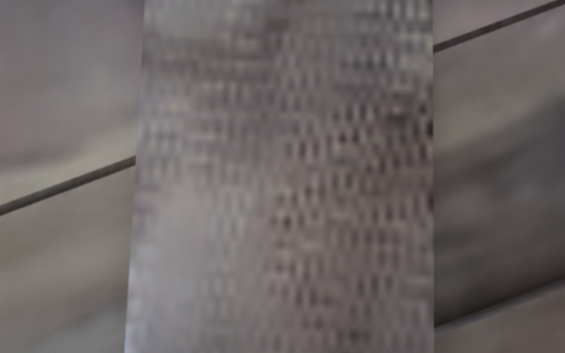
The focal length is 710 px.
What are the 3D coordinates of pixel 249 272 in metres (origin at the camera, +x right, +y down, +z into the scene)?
(-0.004, 0.013, 0.094)

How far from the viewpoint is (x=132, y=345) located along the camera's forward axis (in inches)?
3.66

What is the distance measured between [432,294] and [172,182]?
0.037m

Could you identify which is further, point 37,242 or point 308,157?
point 37,242

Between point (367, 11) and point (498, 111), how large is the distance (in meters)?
0.059

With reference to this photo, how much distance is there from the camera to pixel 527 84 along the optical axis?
14.7 cm

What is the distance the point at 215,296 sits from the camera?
0.093 m

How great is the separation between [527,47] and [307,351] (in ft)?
0.291

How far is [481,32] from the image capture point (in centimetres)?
15.3

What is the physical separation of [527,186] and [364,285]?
0.066 metres

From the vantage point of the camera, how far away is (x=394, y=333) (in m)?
0.092

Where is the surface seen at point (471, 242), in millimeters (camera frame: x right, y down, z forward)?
(38, 13, 143)

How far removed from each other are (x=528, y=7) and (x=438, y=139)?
0.111 ft

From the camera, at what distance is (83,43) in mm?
151

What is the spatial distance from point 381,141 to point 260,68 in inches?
0.76

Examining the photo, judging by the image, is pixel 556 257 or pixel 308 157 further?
pixel 556 257

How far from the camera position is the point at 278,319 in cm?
9.3

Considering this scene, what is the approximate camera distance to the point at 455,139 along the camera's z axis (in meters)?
0.146

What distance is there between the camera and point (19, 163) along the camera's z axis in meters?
0.148

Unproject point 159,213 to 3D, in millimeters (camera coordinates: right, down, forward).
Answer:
(-16, 5, 95)

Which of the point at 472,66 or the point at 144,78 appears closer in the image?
the point at 144,78
